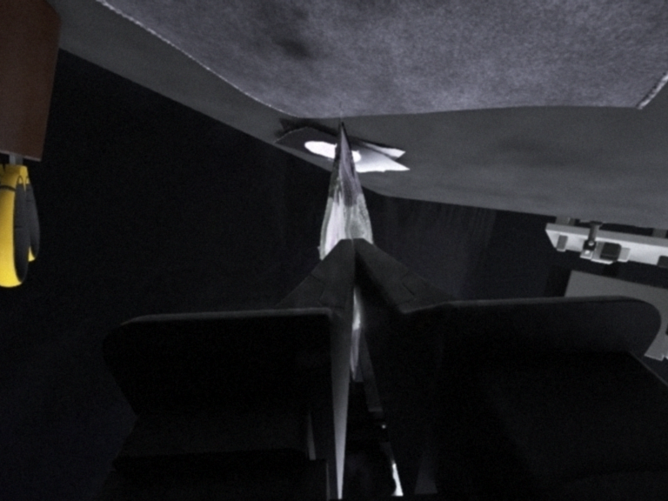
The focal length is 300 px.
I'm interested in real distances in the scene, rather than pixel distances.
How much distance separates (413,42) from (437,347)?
0.606 feet

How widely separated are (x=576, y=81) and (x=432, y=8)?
0.314 feet

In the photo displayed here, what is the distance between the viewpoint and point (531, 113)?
0.216m

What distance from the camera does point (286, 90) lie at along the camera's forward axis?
271mm

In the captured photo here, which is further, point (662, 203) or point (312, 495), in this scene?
point (662, 203)

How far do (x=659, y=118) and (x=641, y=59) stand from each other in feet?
0.257

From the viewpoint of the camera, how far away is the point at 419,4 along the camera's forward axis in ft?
0.462

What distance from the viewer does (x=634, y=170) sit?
27.0 centimetres

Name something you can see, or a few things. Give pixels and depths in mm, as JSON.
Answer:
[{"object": "yellow handled scissors", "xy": [12, 230], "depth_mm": 219}]

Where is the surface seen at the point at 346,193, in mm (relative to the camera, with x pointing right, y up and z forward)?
(8, 36, 189)

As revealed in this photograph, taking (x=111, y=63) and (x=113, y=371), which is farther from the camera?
(x=111, y=63)

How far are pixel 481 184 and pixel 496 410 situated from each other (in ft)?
1.575

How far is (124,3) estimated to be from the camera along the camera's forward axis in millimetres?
197

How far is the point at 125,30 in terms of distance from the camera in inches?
9.40

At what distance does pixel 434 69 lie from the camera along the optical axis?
0.187 m

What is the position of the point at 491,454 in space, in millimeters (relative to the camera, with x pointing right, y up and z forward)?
(19, -24, 35)

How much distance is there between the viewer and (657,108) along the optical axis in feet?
0.578

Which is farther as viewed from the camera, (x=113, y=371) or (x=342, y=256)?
(x=342, y=256)
